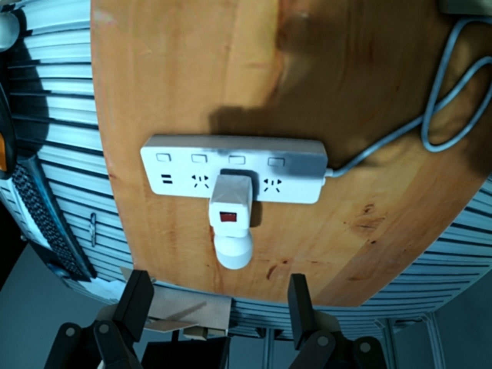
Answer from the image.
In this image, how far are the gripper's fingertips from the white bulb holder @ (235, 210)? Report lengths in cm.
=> 9.2
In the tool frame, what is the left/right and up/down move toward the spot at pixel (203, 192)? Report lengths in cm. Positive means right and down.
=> [-3.6, 3.6]
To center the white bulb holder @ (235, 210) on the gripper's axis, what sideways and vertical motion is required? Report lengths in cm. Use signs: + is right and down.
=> [0.6, 1.8]
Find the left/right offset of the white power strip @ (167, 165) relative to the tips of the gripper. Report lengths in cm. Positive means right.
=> -7.4
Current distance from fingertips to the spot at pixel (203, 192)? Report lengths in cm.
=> 16.3
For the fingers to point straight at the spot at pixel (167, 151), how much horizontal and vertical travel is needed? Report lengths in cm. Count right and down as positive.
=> [-7.1, -2.1]
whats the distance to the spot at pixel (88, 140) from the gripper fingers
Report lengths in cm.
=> 28.5
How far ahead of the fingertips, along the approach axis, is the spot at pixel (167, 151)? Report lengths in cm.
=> 14.5
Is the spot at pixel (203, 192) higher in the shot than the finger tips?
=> yes
